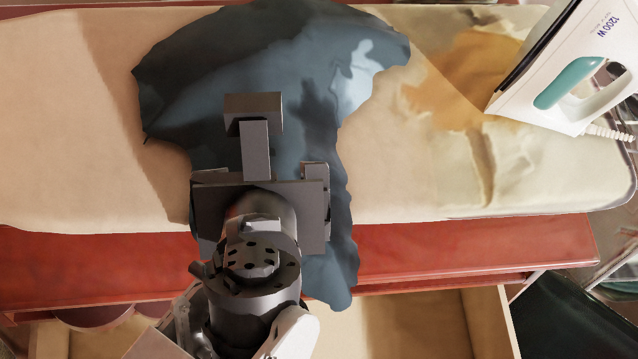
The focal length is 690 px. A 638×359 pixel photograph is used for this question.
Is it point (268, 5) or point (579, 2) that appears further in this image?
point (268, 5)

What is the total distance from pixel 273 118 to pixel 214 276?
0.442 feet

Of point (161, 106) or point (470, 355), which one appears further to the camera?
point (470, 355)

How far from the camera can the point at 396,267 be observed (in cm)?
79.6

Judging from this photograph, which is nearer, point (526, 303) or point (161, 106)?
point (161, 106)

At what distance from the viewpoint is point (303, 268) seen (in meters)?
0.694

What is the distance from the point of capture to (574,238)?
832mm

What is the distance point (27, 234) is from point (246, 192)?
1.209 ft

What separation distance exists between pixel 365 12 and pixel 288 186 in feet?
1.387

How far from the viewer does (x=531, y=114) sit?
0.829 m

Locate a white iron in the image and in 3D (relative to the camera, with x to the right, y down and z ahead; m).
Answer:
(581,42), at (0.271, -0.142, 0.710)

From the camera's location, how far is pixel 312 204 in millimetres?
545

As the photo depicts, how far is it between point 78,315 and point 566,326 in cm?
91.5

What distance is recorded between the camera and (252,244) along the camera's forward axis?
44.0 centimetres

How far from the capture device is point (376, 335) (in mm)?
1095

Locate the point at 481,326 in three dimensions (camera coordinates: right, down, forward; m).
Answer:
(0.248, 0.223, 1.048)

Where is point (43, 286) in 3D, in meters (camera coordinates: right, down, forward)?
(-0.300, 0.117, 0.752)

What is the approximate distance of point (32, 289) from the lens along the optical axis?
750 millimetres
